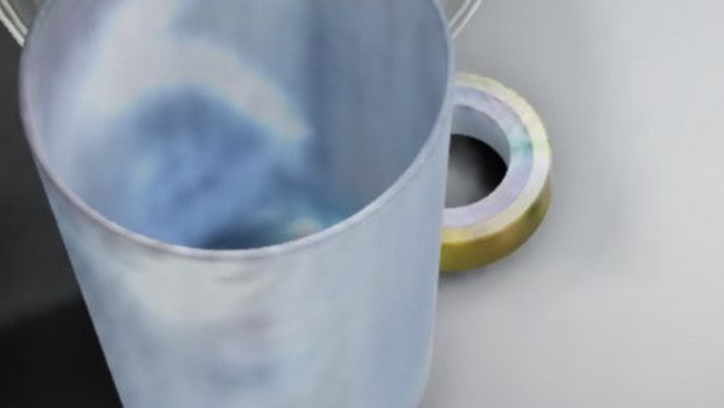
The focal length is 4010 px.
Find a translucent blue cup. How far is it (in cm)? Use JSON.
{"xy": [248, 79], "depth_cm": 88.7}
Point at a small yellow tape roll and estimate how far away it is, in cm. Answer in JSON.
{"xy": [505, 217], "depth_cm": 91.6}
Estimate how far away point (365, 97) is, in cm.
87.8
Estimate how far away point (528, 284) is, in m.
0.920
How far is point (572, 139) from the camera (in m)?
0.943
